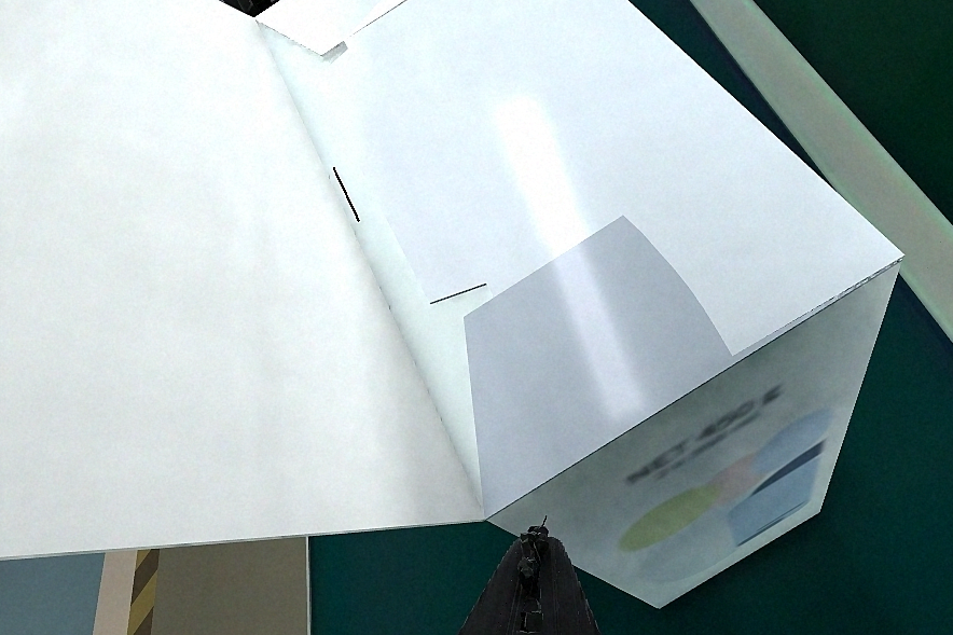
(1) Along the approach axis only, how far from the fingertips to the point at <829, 615>?
(1) 126 millimeters
(2) 87 millimeters
Solution: (1)
(2) Must the end effector translate rightward to align with the point at <739, 323>?
(1) No
(2) Yes
Solution: (2)
(3) How far does the hand need to go straight ahead to be even with the point at <663, 121>?
(1) 15 millimeters
(2) 77 millimeters
(3) 26 millimeters
(4) 45 millimeters
Solution: (2)
(4) how far should the hand go to the side and up or down to be in front of the point at <829, 615>
(1) right: 120 millimeters, down: 157 millimeters
(2) left: 120 millimeters, down: 157 millimeters
(3) right: 120 millimeters, up: 157 millimeters
(4) left: 120 millimeters, up: 157 millimeters
Solution: (1)
(5) At what distance from the camera does the point at <739, 323> appear?
(1) 30 millimeters
(2) 117 millimeters
(3) 59 millimeters
Solution: (2)
(6) On the wrist camera, does the arm need to shift up or down to be pointed dead at the point at <663, 121>?
(1) down
(2) up
Solution: (2)
